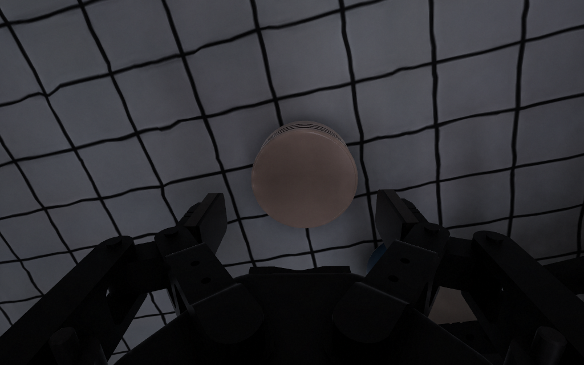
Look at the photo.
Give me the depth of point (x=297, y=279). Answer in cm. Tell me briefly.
Approximately 8.2 cm.
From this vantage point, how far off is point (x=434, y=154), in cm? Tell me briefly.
Roughly 18.6 cm.
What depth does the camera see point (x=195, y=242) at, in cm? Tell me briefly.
Maybe 10.0 cm.
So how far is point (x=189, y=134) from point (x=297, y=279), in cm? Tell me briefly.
Straight line: 14.0 cm.
